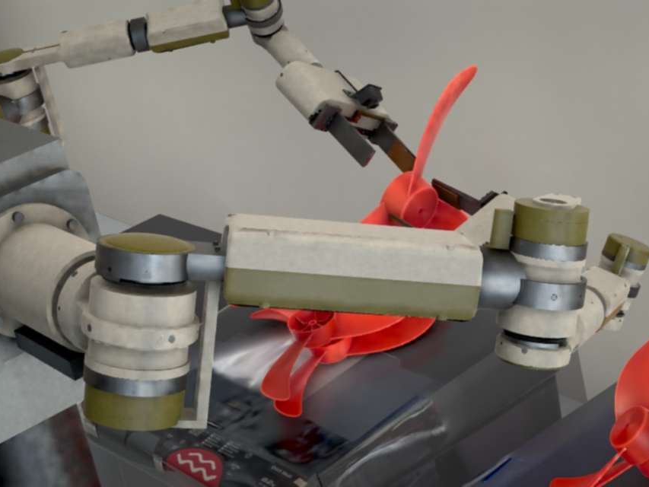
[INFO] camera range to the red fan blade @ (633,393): 1.98 meters.
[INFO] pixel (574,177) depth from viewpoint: 3.53 meters.
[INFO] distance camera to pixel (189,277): 1.20 meters.
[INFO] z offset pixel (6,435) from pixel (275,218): 0.20 meters.
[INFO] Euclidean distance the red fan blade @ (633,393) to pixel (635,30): 1.41 meters.
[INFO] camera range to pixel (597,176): 3.47 meters.
